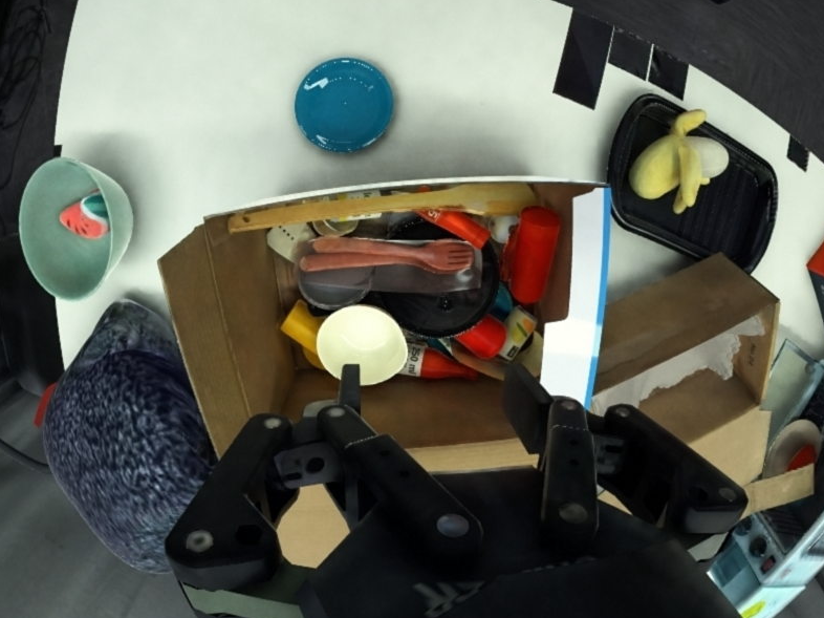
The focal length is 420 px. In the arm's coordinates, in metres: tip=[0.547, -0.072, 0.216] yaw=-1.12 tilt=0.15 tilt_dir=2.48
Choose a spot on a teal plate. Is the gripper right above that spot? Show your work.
Teal plate: at (334, 96)
Going straight down, the gripper lands at: (425, 258)
Error right in the picture ≈ -0.096 m
Error up in the picture ≈ 0.158 m
Picture right, in the arm's axes = (cos(yaw), sin(yaw)) = (cos(-1.12), sin(-1.12)) = (0.436, -0.900)
Picture up, in the arm's axes = (-sin(yaw), cos(yaw)) = (0.900, 0.436)
Move = error right × picture right + error up × picture up = -0.096 × (0.436, -0.900) + 0.158 × (0.900, 0.436) = (0.100, 0.155) m
New position = tip + move = (0.547, -0.072) + (0.100, 0.155) = (0.647, 0.083) m
Length of the move = √(0.100² + 0.155²) = 0.184 m
Lined up (within 0.02 m)? 0.184 ≥ 0.02, so no
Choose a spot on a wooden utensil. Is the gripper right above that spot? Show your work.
Wooden utensil: at (489, 201)
Going straight down, the gripper lands at: (425, 258)
Error right in the picture ≈ 0.055 m
Error up in the picture ≈ 0.057 m
Picture right, in the arm's axes = (cos(yaw), sin(yaw)) = (cos(-1.12), sin(-1.12)) = (0.436, -0.900)
Picture up, in the arm's axes = (-sin(yaw), cos(yaw)) = (0.900, 0.436)
Move = error right × picture right + error up × picture up = 0.055 × (0.436, -0.900) + 0.057 × (0.900, 0.436) = (0.075, -0.025) m
New position = tip + move = (0.547, -0.072) + (0.075, -0.025) = (0.622, -0.097) m
Length of the move = √(0.075² + (-0.025)²) = 0.079 m
Lined up (within 0.02 m)? 0.079 ≥ 0.02, so no
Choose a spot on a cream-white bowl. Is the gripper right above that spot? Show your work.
Cream-white bowl: at (370, 341)
Going straight down, the gripper lands at: (425, 258)
Error right in the picture ≈ -0.050 m
Error up in the picture ≈ -0.085 m
Picture right, in the arm's axes = (cos(yaw), sin(yaw)) = (cos(-1.12), sin(-1.12)) = (0.436, -0.900)
Picture up, in the arm's axes = (-sin(yaw), cos(yaw)) = (0.900, 0.436)
Move = error right × picture right + error up × picture up = -0.050 × (0.436, -0.900) + (-0.085) × (0.900, 0.436) = (-0.098, 0.008) m
New position = tip + move = (0.547, -0.072) + (-0.098, 0.008) = (0.449, -0.064) m
Length of the move = √((-0.098)² + 0.008²) = 0.098 m
Lined up (within 0.02 m)? 0.098 ≥ 0.02, so no
